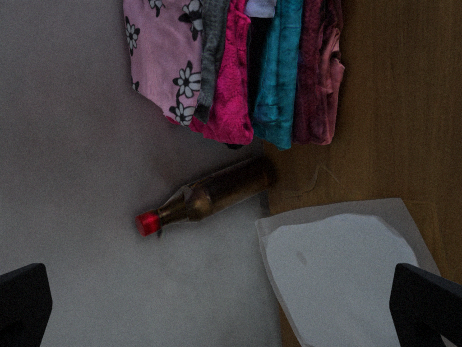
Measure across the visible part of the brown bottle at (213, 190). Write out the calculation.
Actual size ~ 5.6 cm
Edge pixels: (207, 175), (222, 210)
Apparent size = sqrt((222 - 207)**2 + (210 - 175)**2) = 38 px
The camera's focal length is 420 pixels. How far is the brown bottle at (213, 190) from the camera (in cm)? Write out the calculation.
Distance = focal length * actual size / apparent size = 420 * 5.6 / 38 = 61.9 cm
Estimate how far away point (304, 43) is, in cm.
44.6
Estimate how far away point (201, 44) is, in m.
0.424
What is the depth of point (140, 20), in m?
0.475
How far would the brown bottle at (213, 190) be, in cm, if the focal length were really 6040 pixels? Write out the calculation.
Distance = focal length * actual size / apparent size = 6040 * 5.6 / 38 = 890.1 cm
